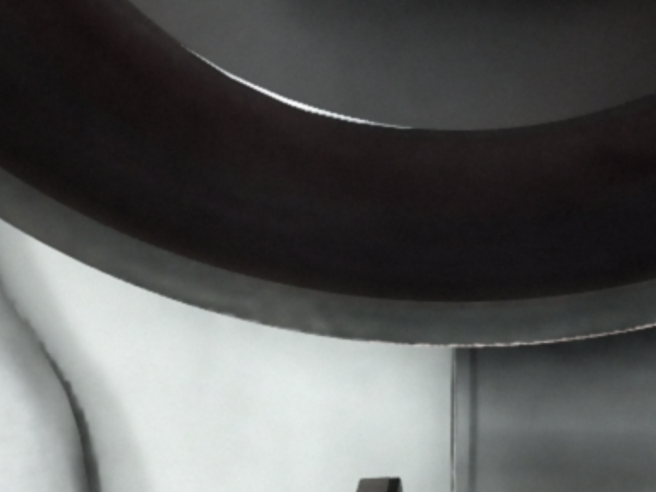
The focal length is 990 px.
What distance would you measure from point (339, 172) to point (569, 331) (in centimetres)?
7.5

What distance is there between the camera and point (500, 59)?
0.218 meters

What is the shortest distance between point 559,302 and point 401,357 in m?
0.068

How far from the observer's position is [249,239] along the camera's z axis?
0.642 ft

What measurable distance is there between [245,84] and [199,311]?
0.173ft

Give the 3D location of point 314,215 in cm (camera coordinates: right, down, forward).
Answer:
(-0.3, -0.6, 21.1)

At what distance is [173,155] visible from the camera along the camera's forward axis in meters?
0.219

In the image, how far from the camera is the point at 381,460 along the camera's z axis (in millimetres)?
226

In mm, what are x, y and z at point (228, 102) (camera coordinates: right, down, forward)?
(-22, -32, 228)

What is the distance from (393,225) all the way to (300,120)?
0.116 ft

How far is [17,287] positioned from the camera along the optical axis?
24.3 centimetres

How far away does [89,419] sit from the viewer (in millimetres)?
239

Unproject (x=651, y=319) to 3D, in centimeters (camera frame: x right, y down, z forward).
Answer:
(5.4, 1.2, 16.0)

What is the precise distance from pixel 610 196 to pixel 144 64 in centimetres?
10.8

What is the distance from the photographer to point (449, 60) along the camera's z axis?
0.220 meters

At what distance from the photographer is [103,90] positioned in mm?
226

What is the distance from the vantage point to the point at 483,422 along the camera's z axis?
7.02 inches

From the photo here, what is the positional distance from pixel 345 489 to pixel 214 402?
36 mm
